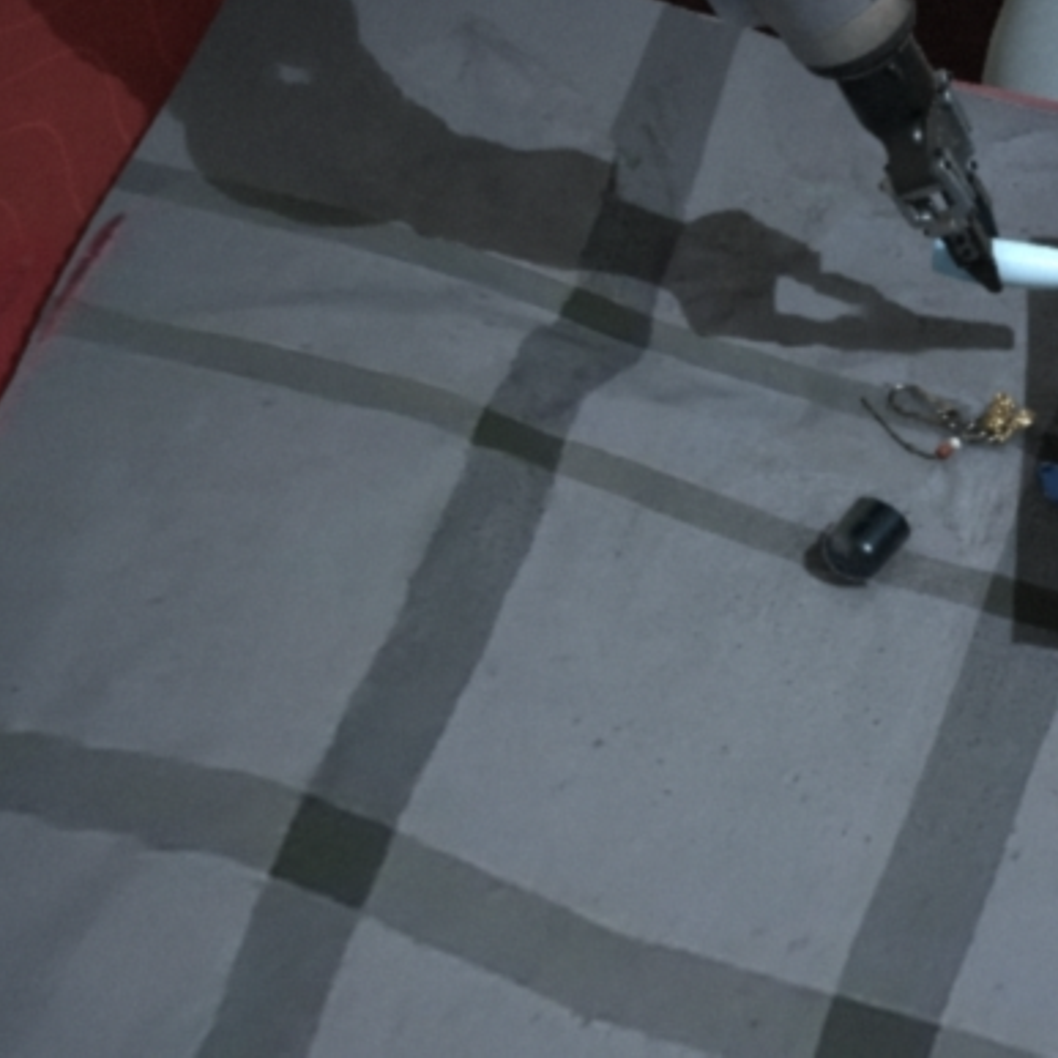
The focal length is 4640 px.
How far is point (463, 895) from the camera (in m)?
2.395
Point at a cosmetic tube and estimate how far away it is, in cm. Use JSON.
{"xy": [1026, 272], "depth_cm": 261.4}
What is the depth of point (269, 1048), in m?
2.316
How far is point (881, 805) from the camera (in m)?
2.456
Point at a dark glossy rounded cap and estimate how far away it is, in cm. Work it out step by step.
Pixel: (865, 548)
Edges: (836, 572), (893, 506)
Apparent size = sqrt((893 - 836)^2 + (572 - 506)^2) = 87 px
Actual size: about 4.9 cm
Distance = focal length * actual size / apparent size = 4640 * 4.9 / 87 = 261.3 cm
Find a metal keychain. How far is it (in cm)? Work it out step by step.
Pixel: (996, 416)
Edges: (894, 409), (1033, 422)
Apparent size = sqrt((1033 - 894)^2 + (422 - 409)^2) = 140 px
Actual size: about 8.0 cm
Distance = focal length * actual size / apparent size = 4640 * 8.0 / 140 = 265.1 cm
